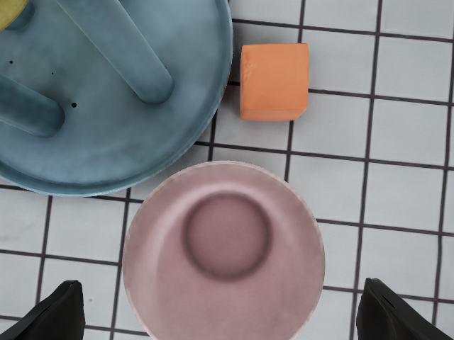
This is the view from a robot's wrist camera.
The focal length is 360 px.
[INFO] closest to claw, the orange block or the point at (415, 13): the orange block
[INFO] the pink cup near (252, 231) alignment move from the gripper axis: right: 1.6 cm, down: 2.0 cm
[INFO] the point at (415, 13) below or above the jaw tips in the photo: above
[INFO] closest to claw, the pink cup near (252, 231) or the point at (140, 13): the pink cup near (252, 231)
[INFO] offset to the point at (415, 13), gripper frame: right: 11.6 cm, up: 10.1 cm, forward: 13.6 cm
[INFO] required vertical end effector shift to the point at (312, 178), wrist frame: up: 0.8 cm
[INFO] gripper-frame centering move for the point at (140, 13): left: 5.3 cm, up: 10.1 cm
